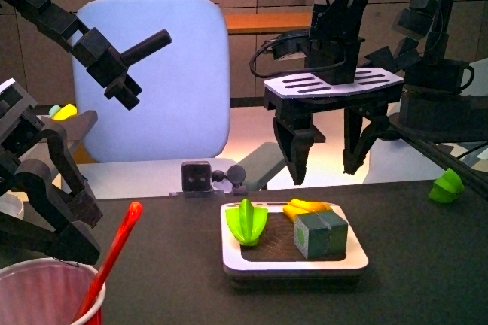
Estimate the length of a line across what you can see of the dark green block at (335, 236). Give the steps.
True span ≈ 4.9 cm
Opposite edges: (329, 210), (340, 253)
Span in pixels = √((340 - 329)² + (253 - 210)²) = 44 px
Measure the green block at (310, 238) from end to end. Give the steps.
True span ≈ 5.2 cm
Opposite edges: (310, 259), (311, 212)
Span in pixels = √((311 - 310)² + (259 - 212)²) = 47 px
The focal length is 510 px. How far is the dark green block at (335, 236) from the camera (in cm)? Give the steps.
Depth = focal length · true span / span in pixels = 510 · 4.9 / 44 = 56.8 cm
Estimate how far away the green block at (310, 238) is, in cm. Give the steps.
Depth = focal length · true span / span in pixels = 510 · 5.2 / 47 = 56.4 cm
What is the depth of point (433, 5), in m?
0.850
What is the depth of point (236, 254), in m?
0.555
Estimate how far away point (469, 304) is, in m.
0.521
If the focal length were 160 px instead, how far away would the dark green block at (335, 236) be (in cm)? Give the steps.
Depth = focal length · true span / span in pixels = 160 · 4.9 / 44 = 17.8 cm
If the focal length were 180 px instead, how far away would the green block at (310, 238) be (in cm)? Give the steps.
Depth = focal length · true span / span in pixels = 180 · 5.2 / 47 = 19.9 cm
